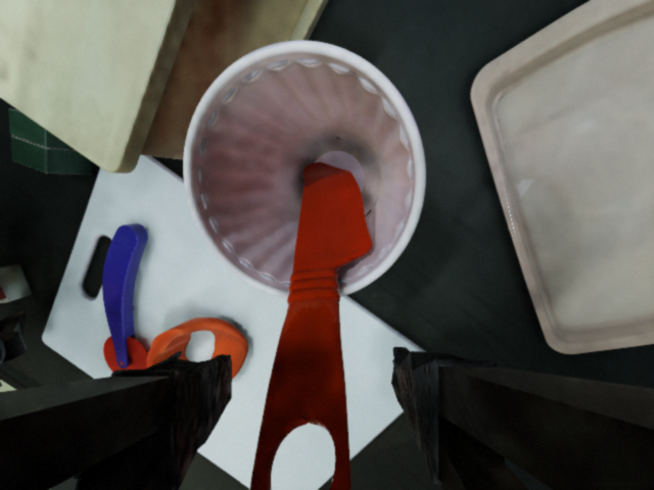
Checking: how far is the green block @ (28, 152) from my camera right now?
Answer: 8.3 inches.
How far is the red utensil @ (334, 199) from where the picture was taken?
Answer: 6.2 inches.
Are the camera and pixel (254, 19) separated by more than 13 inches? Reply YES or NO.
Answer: NO.
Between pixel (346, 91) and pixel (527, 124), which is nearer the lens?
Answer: Pixel (346, 91).
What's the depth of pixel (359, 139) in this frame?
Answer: 7.1 inches.
